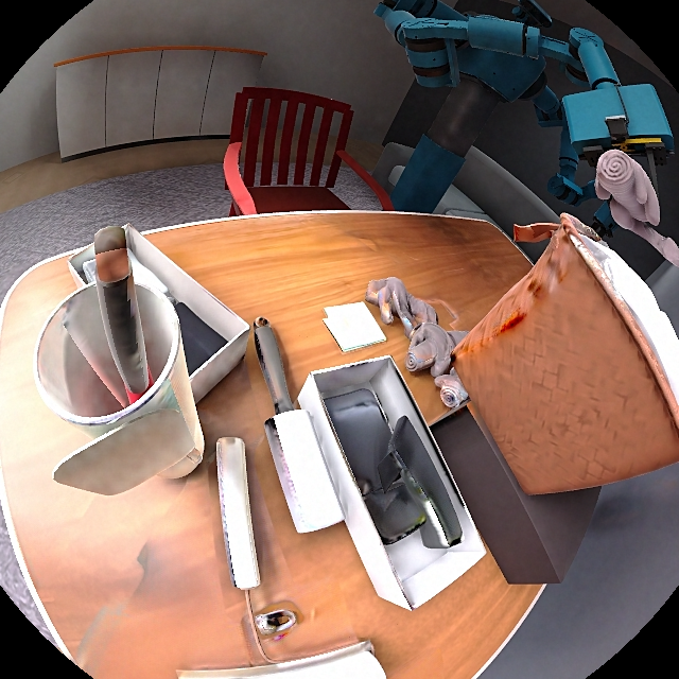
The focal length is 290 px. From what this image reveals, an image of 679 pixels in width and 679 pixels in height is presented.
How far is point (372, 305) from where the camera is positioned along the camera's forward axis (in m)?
0.410

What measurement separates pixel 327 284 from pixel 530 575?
1.527 ft

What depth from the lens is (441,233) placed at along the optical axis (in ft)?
2.145

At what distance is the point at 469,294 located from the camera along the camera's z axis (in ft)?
1.747

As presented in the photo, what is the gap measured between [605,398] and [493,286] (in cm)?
52.5

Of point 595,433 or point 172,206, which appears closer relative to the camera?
point 595,433

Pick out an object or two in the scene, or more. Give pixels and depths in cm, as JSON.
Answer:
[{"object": "pale folded cloth", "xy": [351, 335], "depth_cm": 35.8}, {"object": "lint roller", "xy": [297, 442], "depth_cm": 22.3}, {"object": "brown woven basket", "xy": [538, 361], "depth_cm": 18.3}, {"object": "dark folded accessory", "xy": [406, 449], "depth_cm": 24.6}]

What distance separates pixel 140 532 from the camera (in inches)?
6.41

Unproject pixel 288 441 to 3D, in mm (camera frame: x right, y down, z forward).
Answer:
(-42, 83, 223)

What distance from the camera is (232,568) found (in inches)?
6.38

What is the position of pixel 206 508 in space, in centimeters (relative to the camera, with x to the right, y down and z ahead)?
(-11.4, 14.4, 19.9)

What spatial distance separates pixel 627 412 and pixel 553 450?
7.6 centimetres

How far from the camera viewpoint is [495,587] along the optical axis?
221 mm

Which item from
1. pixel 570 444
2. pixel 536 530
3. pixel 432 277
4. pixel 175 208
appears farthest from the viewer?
pixel 175 208

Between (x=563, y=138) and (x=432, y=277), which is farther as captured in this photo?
(x=563, y=138)

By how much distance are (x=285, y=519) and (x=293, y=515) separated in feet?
0.081

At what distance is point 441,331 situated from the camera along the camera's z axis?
0.356m

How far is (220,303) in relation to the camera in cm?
25.3
